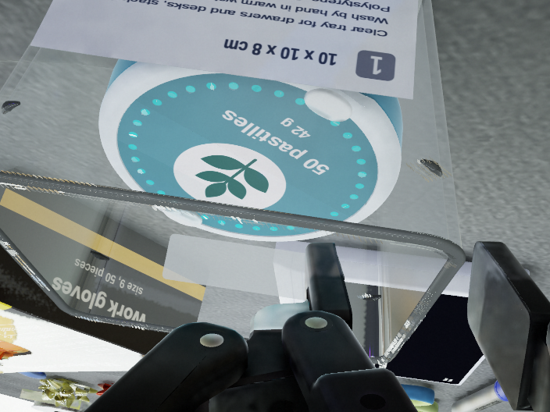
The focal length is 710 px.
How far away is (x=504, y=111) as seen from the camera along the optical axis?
0.723 ft

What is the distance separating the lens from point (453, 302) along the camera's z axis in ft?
1.103

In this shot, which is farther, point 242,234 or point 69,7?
point 242,234

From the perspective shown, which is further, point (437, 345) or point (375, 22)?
point (437, 345)

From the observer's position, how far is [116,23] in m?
0.150

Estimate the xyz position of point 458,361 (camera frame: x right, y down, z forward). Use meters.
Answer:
(0.113, 0.096, 0.434)

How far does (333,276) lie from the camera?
0.148 metres

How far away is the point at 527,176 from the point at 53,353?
267mm

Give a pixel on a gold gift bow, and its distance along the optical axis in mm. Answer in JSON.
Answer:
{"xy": [51, 388], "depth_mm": 849}

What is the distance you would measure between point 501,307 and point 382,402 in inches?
2.50

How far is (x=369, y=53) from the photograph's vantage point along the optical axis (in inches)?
5.82

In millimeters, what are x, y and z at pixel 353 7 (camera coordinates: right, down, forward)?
(17, -44, 156)

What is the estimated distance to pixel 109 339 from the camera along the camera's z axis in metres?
0.347

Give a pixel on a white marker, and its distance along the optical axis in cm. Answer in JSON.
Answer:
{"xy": [464, 409], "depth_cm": 59.1}

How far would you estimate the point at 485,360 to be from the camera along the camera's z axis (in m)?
0.484

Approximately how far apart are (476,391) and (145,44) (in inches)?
20.15

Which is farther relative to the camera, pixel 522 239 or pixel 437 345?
pixel 437 345

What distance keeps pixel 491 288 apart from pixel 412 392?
1.472ft

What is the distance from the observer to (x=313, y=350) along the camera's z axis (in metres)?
0.116
